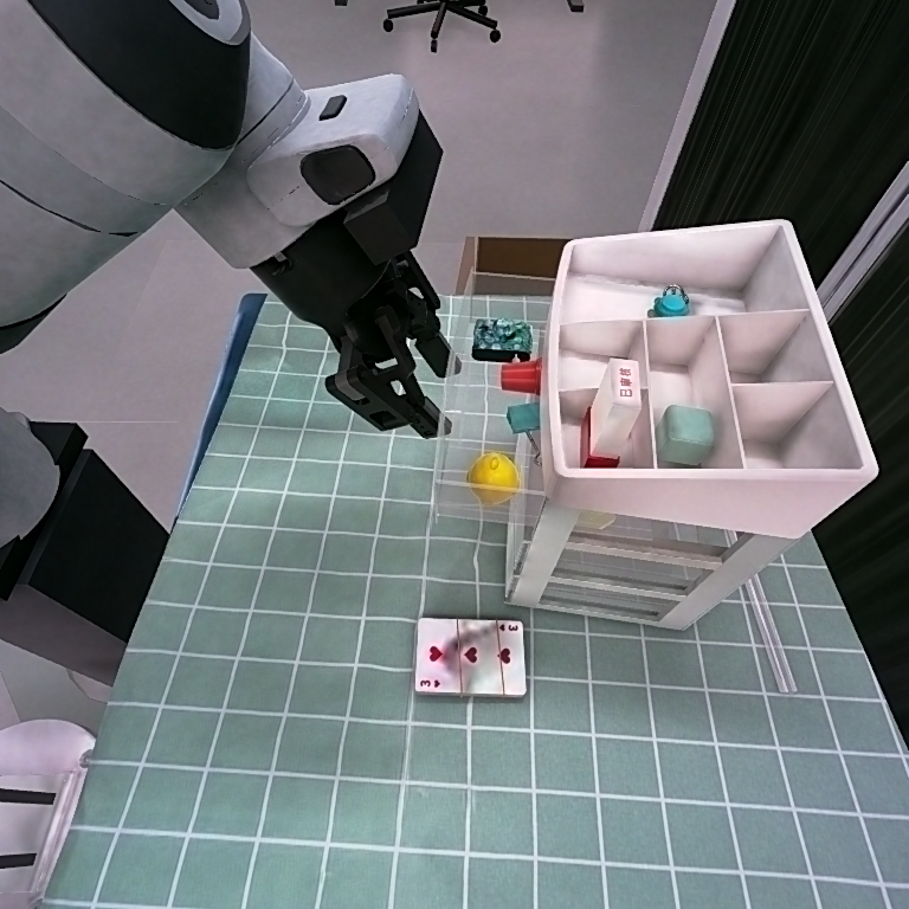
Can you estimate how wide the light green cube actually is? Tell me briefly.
Somewhere near 3.4 centimeters.

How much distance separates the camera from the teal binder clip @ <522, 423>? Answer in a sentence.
I'd say 40.1 centimeters.

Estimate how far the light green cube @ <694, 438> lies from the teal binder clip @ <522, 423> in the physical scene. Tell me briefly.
Just about 12.9 centimeters.

